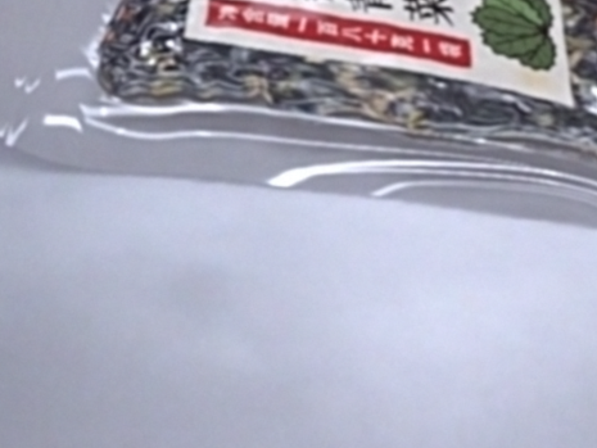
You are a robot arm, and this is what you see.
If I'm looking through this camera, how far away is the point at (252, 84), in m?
0.411 m.
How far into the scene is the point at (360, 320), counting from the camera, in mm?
370 mm.
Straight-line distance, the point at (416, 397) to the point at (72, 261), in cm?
9.6 cm.
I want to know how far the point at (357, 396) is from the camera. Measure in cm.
35.2 cm.
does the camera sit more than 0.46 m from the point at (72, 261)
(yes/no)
No.
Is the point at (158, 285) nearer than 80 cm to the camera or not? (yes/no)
Yes.
